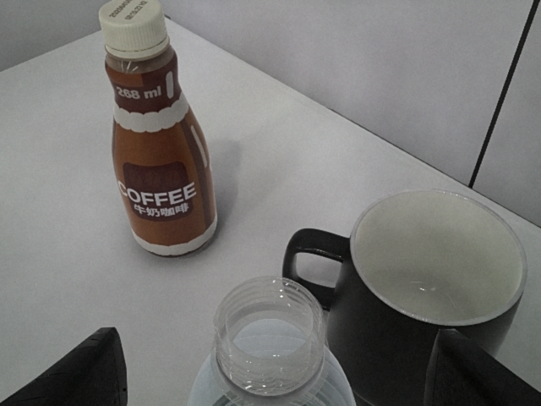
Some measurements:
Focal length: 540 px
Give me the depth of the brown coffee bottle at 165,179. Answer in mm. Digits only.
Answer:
308
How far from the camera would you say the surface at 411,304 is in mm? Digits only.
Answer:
331
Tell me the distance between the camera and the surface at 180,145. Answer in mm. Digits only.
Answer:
302
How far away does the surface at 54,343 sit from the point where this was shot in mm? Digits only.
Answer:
322
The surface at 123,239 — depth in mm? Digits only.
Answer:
377
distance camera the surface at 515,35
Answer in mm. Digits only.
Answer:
322
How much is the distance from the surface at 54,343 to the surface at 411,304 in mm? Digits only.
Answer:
217
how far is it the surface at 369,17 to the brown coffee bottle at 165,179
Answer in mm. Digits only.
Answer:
200
